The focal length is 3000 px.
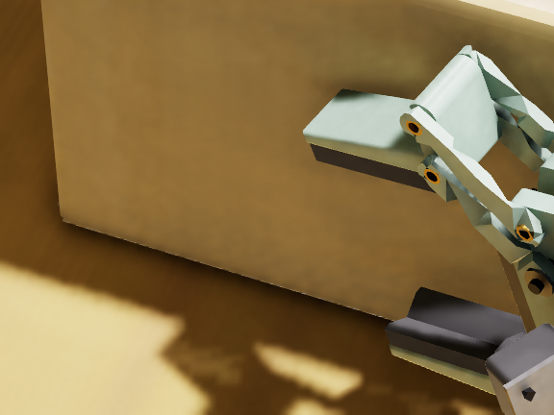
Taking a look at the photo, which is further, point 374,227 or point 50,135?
point 50,135

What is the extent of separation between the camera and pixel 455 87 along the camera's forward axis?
34.99 inches

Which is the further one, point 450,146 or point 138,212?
point 138,212

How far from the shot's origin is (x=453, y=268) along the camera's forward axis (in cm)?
100.3

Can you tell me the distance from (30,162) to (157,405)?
116 millimetres

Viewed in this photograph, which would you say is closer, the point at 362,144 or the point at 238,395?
the point at 362,144

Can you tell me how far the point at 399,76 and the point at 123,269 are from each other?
164 millimetres

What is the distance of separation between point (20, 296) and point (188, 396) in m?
0.07

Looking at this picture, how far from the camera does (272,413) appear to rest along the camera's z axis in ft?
3.34

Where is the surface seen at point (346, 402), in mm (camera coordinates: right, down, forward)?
(24, 67, 1021)

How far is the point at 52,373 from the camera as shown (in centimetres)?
102.8

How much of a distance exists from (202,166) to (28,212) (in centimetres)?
8.9

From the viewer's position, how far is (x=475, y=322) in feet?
3.22

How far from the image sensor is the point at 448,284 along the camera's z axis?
1011mm

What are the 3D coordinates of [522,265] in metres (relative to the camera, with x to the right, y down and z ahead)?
(0.074, 0.017, 0.900)

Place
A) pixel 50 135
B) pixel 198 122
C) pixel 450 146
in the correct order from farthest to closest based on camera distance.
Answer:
pixel 50 135
pixel 198 122
pixel 450 146

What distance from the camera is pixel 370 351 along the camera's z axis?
40.70 inches

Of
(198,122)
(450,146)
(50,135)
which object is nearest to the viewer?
(450,146)

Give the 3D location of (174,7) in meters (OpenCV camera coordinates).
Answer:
(-0.032, -0.063, 0.948)

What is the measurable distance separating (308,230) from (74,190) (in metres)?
0.09

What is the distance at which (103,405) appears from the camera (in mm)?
1020

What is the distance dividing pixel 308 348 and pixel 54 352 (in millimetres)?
88

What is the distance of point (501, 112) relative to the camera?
0.91 meters
